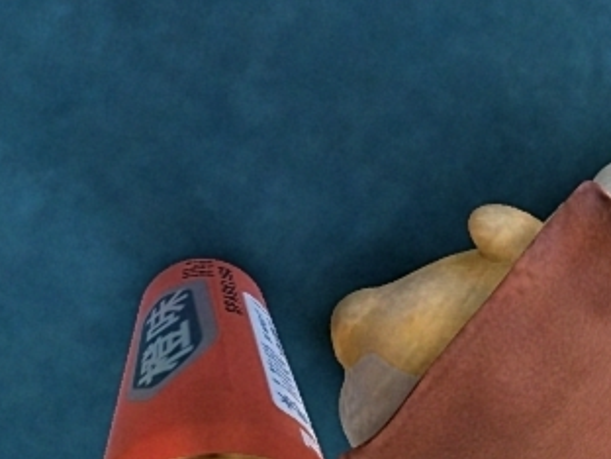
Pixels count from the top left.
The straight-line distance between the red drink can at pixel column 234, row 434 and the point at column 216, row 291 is 9.0 cm.
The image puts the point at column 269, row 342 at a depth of 17.3 cm.
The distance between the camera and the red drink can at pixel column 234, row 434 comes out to 11.1 cm.
